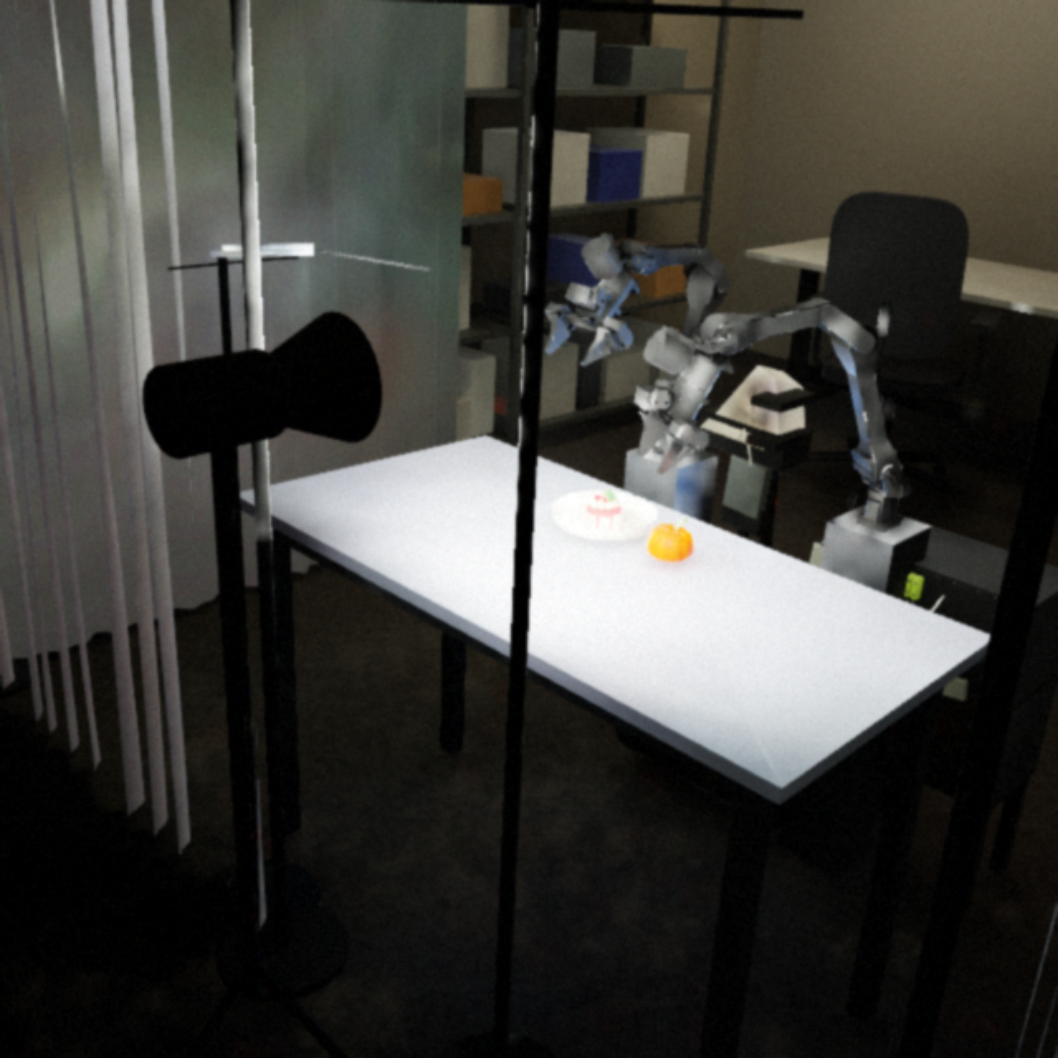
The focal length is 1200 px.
More than 0.05 metres wide: is that true of the orange pumpkin? Yep.
Quick one: depth of the plate? 2.22 metres.
